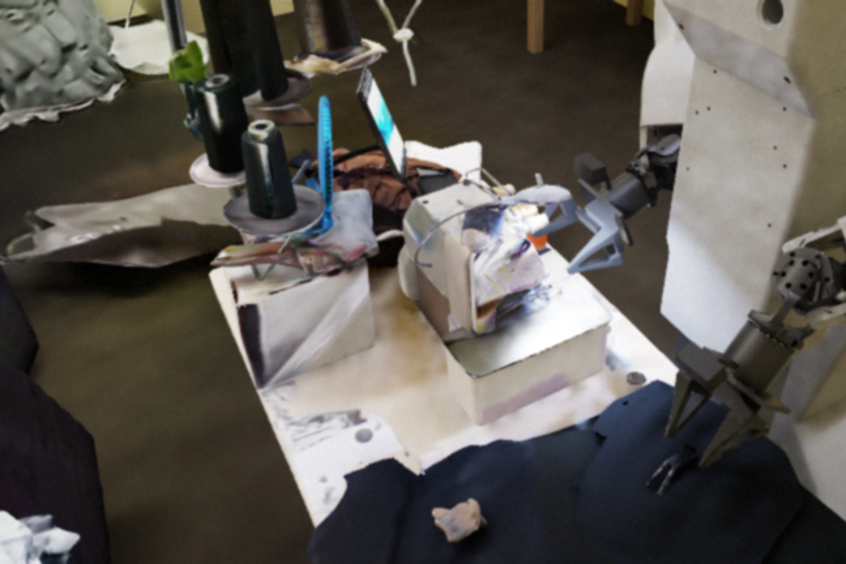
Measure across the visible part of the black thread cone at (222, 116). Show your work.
Physical size ≈ 11.5 cm
Opposite edges: (214, 74), (234, 172)
Apparent size = √((234 − 214)² + (172 − 74)²) = 100 px
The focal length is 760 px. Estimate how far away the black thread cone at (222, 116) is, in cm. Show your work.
Depth = focal length × physical size ÷ apparent size = 760 × 11.5 ÷ 100 = 87.4 cm
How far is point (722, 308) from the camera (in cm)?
96.8
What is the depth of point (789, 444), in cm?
126.7
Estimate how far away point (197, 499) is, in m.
1.76
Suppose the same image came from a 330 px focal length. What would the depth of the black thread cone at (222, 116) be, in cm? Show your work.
Depth = focal length × physical size ÷ apparent size = 330 × 11.5 ÷ 100 = 38.0 cm
